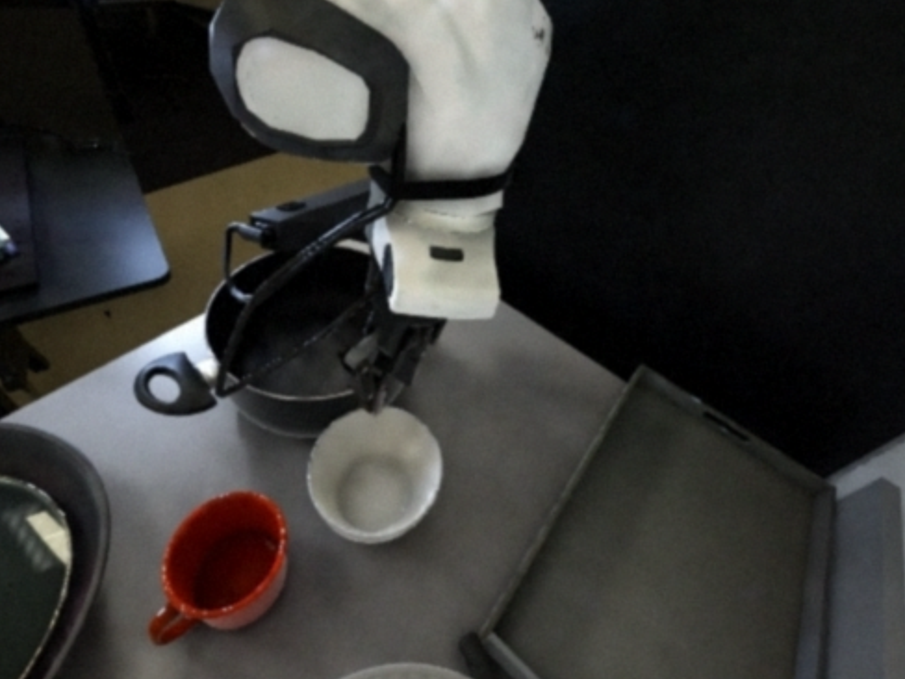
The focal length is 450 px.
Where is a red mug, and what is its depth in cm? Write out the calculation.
Pixel: (238, 585)
Opposite edges: (163, 560), (283, 586)
Size in the image = √((283 − 163)² + (586 − 560)²) = 123 px
Real size ≈ 10.5 cm
Distance from the camera = focal length × real size / size in the image = 450 × 10.5 / 123 = 38.4 cm
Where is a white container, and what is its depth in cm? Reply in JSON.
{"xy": [381, 470], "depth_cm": 50.6}
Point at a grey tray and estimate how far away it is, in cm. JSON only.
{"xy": [701, 598], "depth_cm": 46.7}
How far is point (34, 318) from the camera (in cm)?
54.0
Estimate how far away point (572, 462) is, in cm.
55.9
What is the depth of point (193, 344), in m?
0.590
